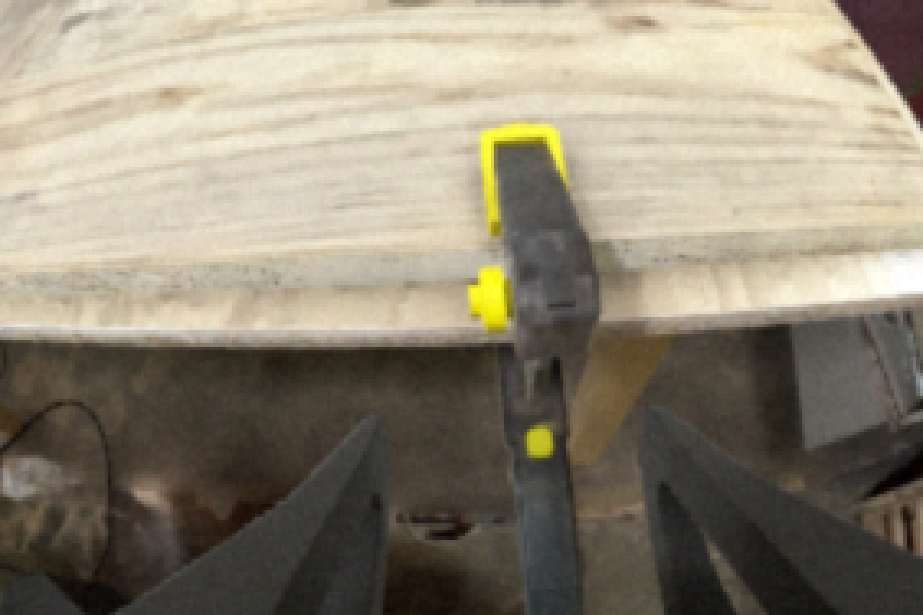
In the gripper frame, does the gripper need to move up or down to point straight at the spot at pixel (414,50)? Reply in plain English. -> In the tool frame, the vertical direction toward the spot at pixel (414,50) is up.
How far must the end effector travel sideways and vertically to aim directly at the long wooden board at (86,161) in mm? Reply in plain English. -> To face the long wooden board at (86,161) head-on, the hand should translate 184 mm to the left and 21 mm up.
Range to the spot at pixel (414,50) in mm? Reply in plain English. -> The spot at pixel (414,50) lies at roughly 245 mm from the camera.
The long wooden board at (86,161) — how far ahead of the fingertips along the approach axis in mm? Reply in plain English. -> The remaining forward travel before the fingers are even with the long wooden board at (86,161) is 134 mm.
